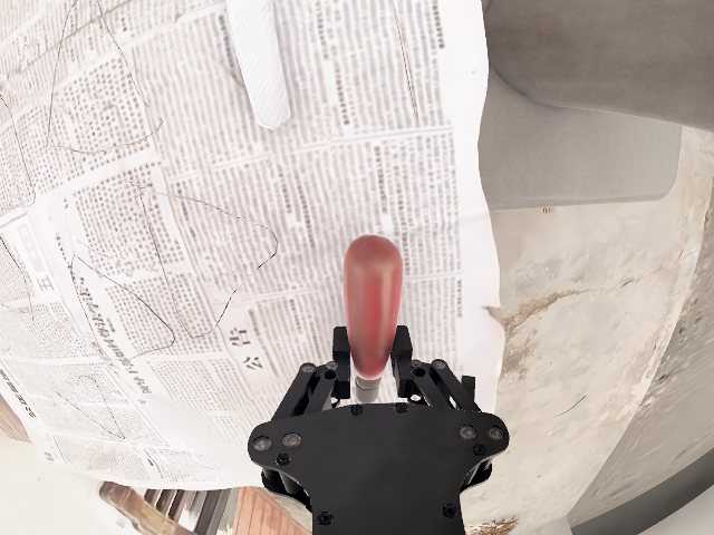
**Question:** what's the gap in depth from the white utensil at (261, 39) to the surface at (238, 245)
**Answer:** 5.0 cm

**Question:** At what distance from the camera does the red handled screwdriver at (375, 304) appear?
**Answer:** 13.4 cm

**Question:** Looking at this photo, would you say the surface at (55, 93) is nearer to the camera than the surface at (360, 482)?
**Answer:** no

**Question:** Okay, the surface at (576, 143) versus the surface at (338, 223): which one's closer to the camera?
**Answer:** the surface at (338, 223)

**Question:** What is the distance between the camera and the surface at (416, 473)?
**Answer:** 9.2 cm

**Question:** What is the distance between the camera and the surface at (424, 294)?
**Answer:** 17.4 cm

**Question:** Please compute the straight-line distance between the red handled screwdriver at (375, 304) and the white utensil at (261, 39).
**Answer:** 11.5 cm

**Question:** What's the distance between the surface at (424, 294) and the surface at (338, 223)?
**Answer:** 5.7 cm

